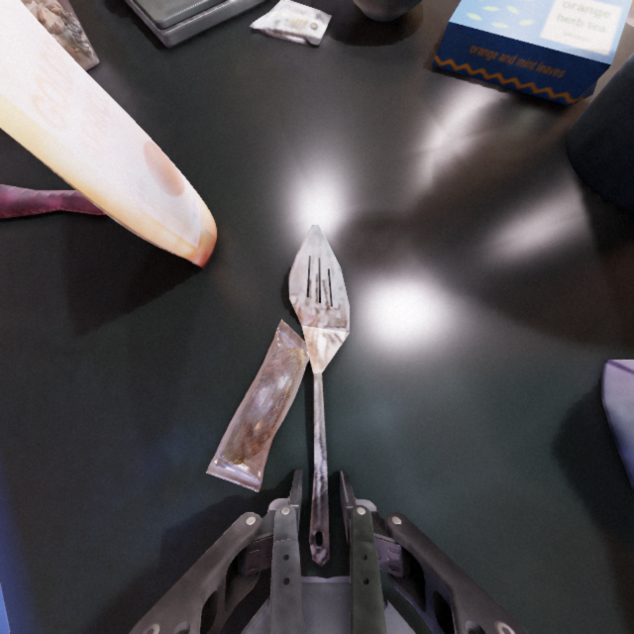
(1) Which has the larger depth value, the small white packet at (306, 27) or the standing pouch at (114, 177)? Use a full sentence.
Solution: From the camera's viewpoint, the farther of the small white packet at (306, 27) and the standing pouch at (114, 177) is the small white packet.
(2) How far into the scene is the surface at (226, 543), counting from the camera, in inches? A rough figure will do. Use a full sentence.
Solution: The image puts the surface at (226, 543) at a depth of 4 in.
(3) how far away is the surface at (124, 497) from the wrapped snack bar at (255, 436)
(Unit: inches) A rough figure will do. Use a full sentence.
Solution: The 3D distance between the wrapped snack bar at (255, 436) and the surface at (124, 497) comes to 5 in.
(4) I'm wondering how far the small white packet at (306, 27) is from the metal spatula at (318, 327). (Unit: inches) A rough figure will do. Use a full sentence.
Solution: Measured in 3D, the distance from the metal spatula at (318, 327) to the small white packet at (306, 27) is 17 in.
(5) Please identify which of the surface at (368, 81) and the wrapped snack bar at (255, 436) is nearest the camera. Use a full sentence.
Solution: Measured from the camera, the closer of the surface at (368, 81) and the wrapped snack bar at (255, 436) is the wrapped snack bar at (255, 436).
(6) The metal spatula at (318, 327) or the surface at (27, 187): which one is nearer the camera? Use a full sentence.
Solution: Between the surface at (27, 187) and the metal spatula at (318, 327), the nearer to the camera turns out to be the metal spatula at (318, 327).
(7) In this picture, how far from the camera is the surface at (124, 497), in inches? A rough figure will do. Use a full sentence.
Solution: The surface at (124, 497) sits 6 in from the camera.
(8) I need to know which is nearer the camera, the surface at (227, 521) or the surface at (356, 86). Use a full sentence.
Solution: Comparing the surface at (227, 521) with the surface at (356, 86), the nearer to the camera is the surface at (227, 521).
